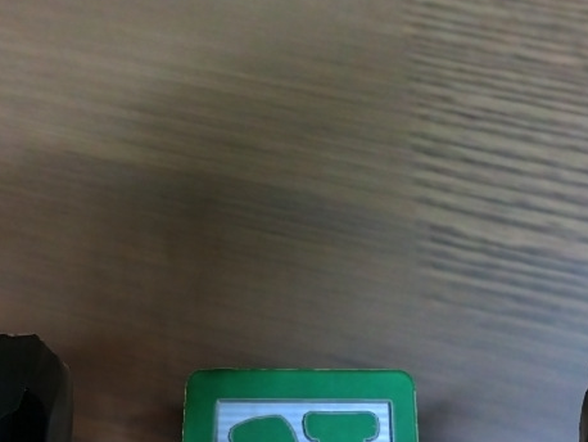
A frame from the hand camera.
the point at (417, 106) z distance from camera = 15.0 centimeters
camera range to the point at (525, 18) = 15.8 centimeters
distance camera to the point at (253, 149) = 14.6 centimeters
